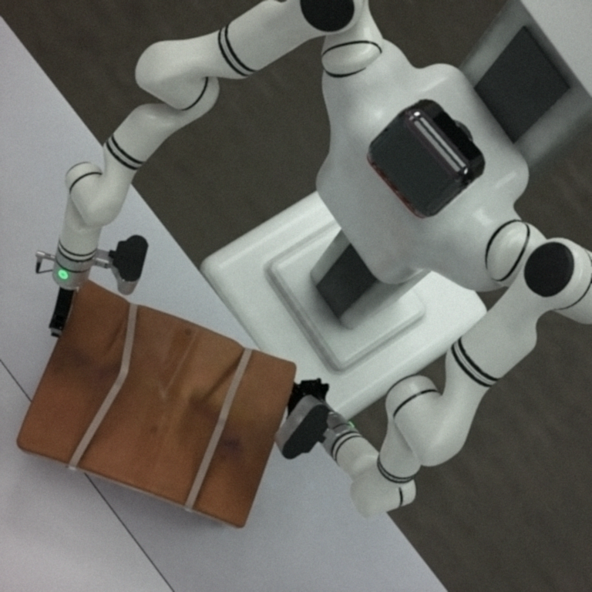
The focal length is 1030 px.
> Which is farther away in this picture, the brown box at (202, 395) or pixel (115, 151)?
the brown box at (202, 395)
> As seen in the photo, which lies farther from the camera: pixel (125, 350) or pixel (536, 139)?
Pixel (125, 350) is deeper.
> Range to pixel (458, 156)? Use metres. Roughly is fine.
Around 1.1 m.
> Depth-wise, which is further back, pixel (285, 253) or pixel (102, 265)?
The farther one is pixel (285, 253).
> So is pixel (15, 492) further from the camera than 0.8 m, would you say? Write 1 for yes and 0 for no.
1
